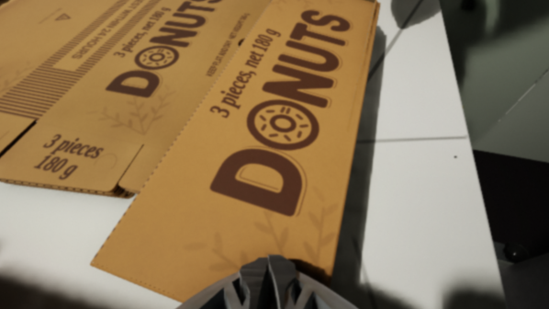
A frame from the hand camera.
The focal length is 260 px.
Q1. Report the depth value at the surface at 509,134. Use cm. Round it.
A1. 104 centimeters

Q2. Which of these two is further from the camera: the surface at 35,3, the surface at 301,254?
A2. The surface at 35,3

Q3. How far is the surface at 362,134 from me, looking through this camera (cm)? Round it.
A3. 21 centimeters

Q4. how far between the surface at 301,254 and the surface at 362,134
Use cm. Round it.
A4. 13 centimeters

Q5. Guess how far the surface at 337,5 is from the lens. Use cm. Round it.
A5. 24 centimeters

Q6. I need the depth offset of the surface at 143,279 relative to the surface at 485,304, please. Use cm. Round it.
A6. -4 centimeters

